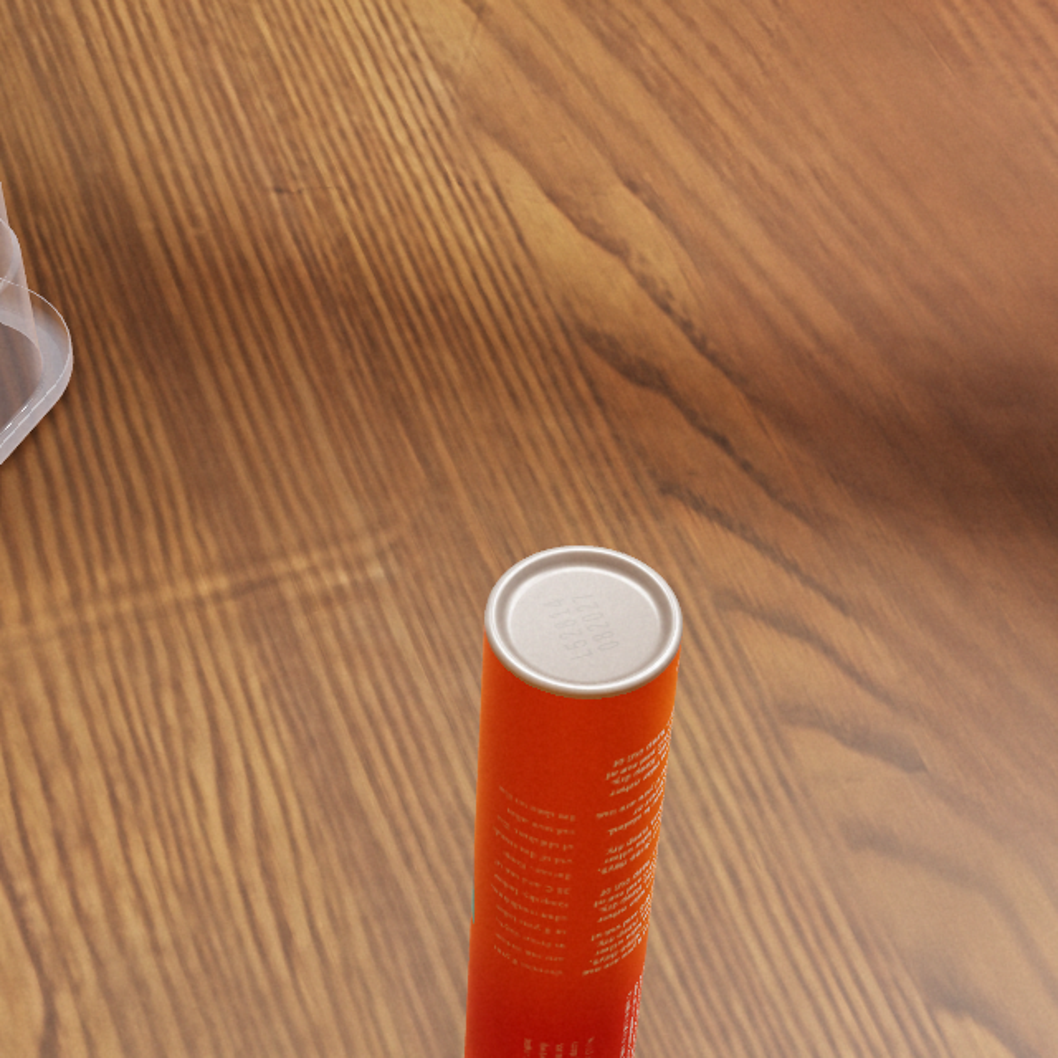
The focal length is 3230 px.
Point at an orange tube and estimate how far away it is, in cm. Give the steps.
Pixel: (590, 890)
Edges: (476, 799), (662, 807)
Size in the image = √((662 − 476)² + (807 − 799)²) = 186 px
Real size ≈ 2.8 cm
Distance from the camera = focal length × real size / size in the image = 3230 × 2.8 / 186 = 48.6 cm
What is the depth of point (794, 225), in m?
0.717
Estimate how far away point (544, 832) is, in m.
0.469
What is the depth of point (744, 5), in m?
0.770
